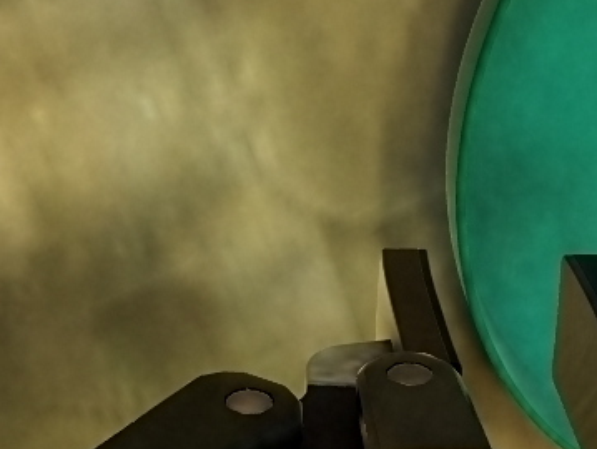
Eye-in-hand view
Which one's nearer, point (381, 419) or point (398, 290)?

point (381, 419)

Of point (288, 444) and point (476, 22), which lies nearer to the camera?

point (288, 444)

Compute the norm of the vector from point (374, 350) to point (506, 231). Round it. Spell it out.

five inches

I'm trying to figure out if point (453, 353) or point (506, 231) is closer to the camera. Which?

point (453, 353)

I'm wondering how far point (453, 353) is from point (288, 444). Round it. Spell it out.

one inch

Say the depth of point (374, 350). Round it. Spell it out.

six inches

Calculate the distance from point (476, 22) to point (398, 290). Round it. Spell it out.

four inches

